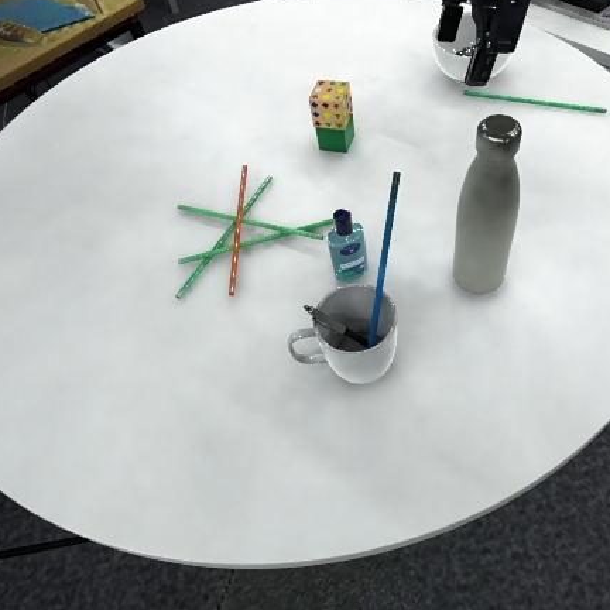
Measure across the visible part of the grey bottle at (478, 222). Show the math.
Real size ≈ 6.8 cm
Edges: (456, 219), (515, 228)
Apparent size = √((515 − 456)² + (228 − 219)²) = 60 px
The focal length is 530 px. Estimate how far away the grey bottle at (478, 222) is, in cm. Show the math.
Distance from the camera = focal length × real size / apparent size = 530 × 6.8 / 60 = 60.1 cm
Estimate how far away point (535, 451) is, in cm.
58.1
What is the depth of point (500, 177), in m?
0.55
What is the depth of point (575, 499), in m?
1.23
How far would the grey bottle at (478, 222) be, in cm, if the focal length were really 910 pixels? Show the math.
Distance from the camera = focal length × real size / apparent size = 910 × 6.8 / 60 = 103.1 cm
